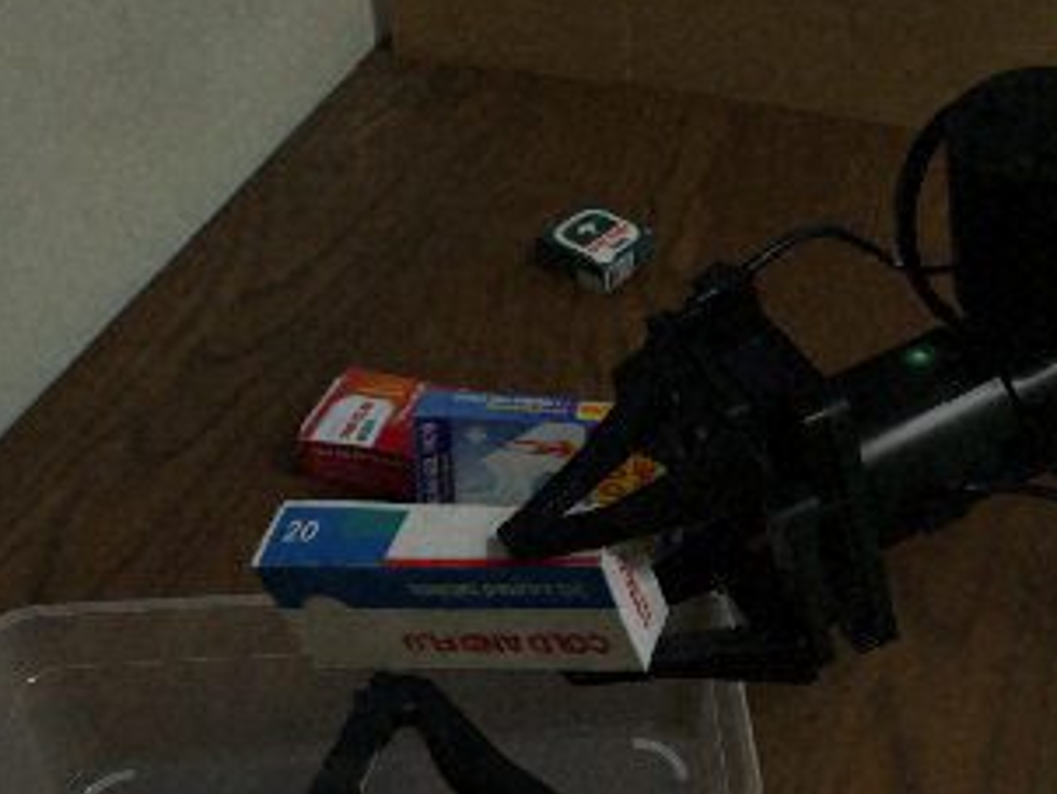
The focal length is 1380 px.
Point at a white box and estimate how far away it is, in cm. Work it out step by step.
Position in the image: (446, 582)
Opposite edges: (263, 583), (657, 588)
Size in the image = √((657 − 263)² + (588 − 583)²) = 394 px
Real size ≈ 12.3 cm
Depth = focal length × real size / size in the image = 1380 × 12.3 / 394 = 43.1 cm
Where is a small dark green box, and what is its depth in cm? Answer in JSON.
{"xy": [610, 250], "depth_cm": 96.6}
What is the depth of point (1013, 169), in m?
0.370
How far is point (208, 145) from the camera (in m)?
0.996
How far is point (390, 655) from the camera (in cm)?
44.5
